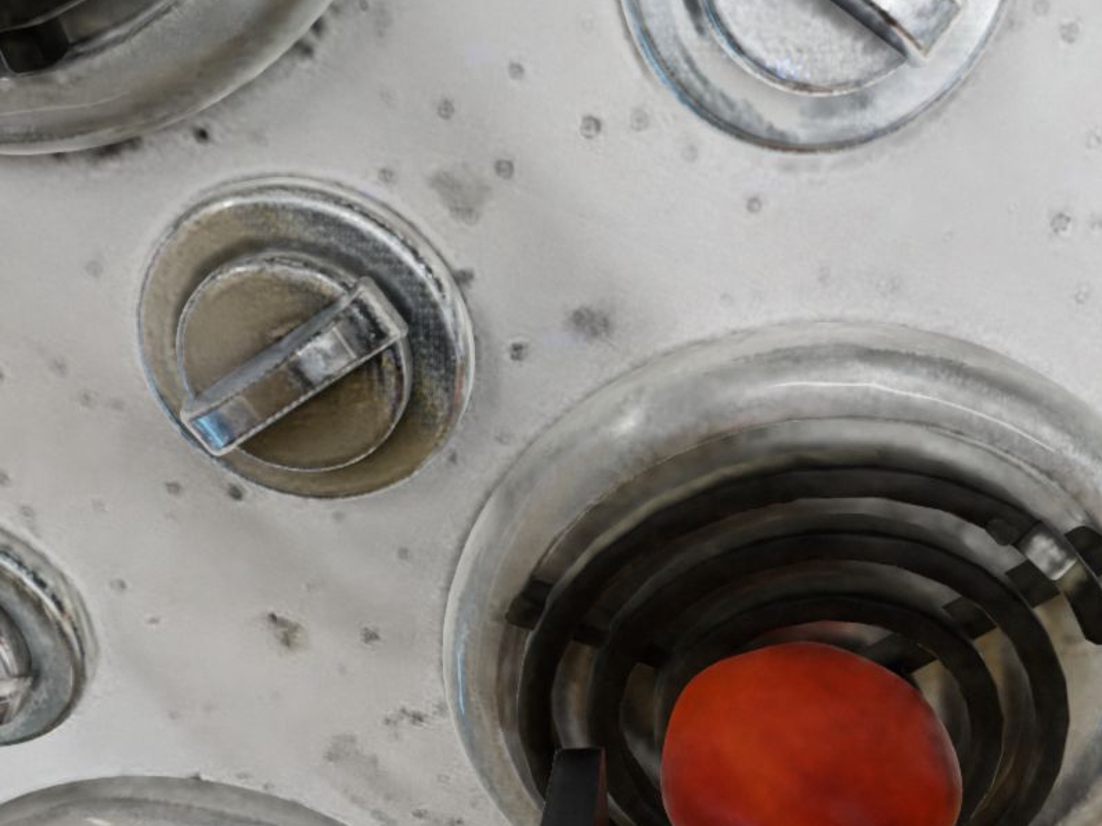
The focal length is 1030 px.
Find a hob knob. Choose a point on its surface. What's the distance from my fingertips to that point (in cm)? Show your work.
Where the fingertips would meet: pixel (854, 755), depth ≈ 16.4 cm
Hob knob: pixel (321, 347), depth ≈ 14.7 cm
Ahead = object depth - fingertip depth = 14.7 - 16.4 = -1.7 cm
Right of the fingertips ≈ -8.0 cm
Down from the fingertips ≈ -6.2 cm
Distance = √(ahead² + right² + down²) = √((-1.7)² + (-8.0)² + (-6.2)²) = 10.3 cm
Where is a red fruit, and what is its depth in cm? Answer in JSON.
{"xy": [752, 783], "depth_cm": 14.2}
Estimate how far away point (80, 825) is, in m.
0.206
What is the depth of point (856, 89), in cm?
13.6
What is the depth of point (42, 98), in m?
0.138
